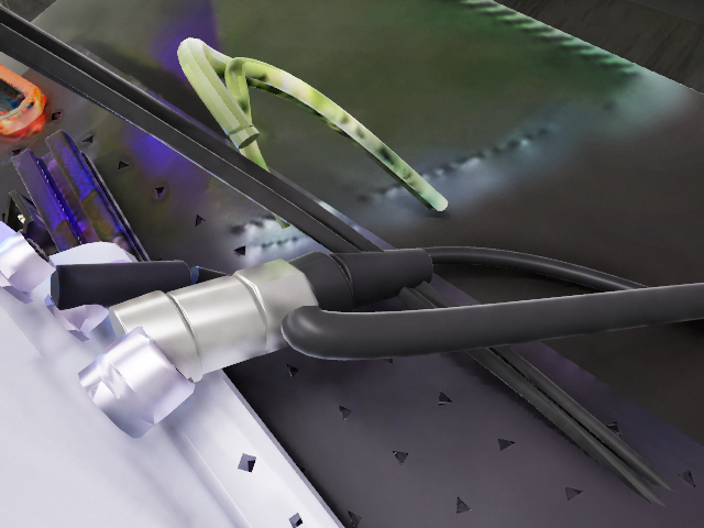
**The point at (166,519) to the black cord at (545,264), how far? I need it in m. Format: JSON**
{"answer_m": 0.167}

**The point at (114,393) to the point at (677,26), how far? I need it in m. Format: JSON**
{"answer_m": 1.416}

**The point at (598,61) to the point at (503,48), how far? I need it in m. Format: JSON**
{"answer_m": 0.043}

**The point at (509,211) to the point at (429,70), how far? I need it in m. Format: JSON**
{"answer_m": 0.085}

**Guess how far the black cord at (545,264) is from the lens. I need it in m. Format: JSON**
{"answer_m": 0.250}

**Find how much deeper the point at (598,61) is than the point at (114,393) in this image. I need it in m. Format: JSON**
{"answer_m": 0.144}

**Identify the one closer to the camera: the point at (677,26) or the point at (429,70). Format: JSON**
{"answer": "point at (429,70)"}

